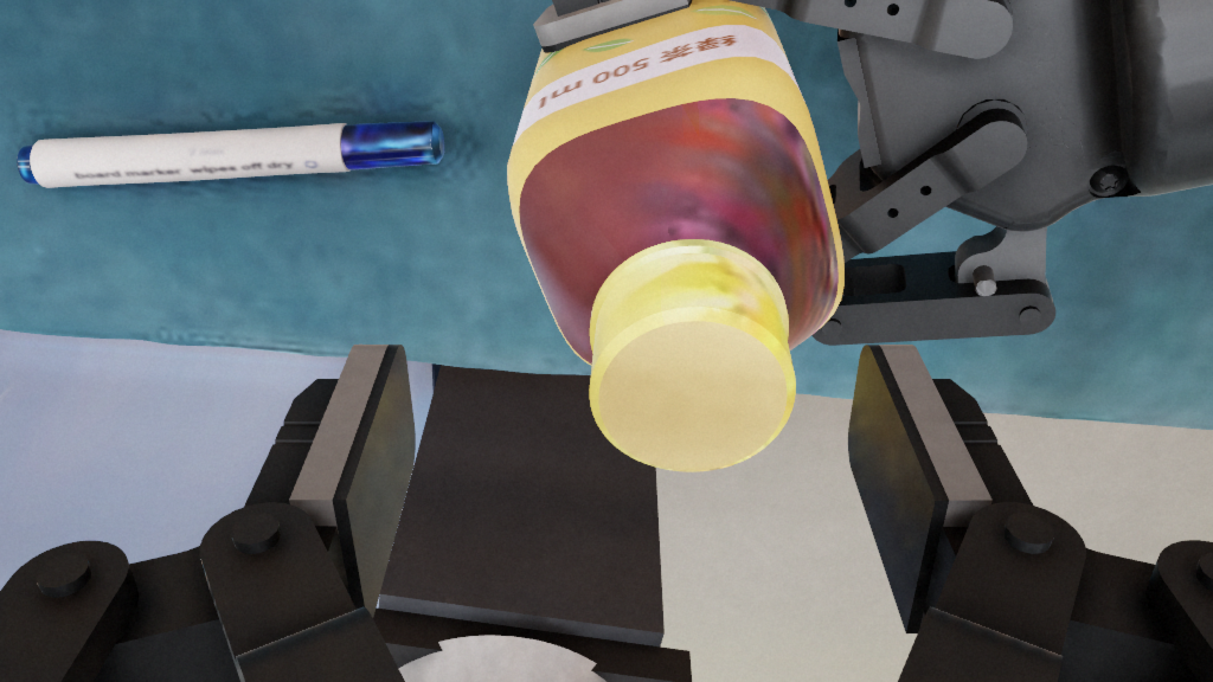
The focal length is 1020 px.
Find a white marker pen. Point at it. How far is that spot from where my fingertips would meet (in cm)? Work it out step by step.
Where the fingertips would meet: at (632, 394), depth: about 15.6 cm
White marker pen: at (288, 149), depth: about 35.3 cm
Ahead = object depth - fingertip depth = 35.3 - 15.6 = 19.7 cm
Right of the fingertips: about -11.4 cm
Down from the fingertips: about -7.4 cm
Distance = sqrt(ahead^2 + right^2 + down^2) = sqrt(19.7^2 + (-11.4)^2 + (-7.4)^2) = 23.9 cm
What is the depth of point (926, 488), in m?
0.121
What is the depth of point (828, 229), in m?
0.193
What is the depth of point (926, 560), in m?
0.123
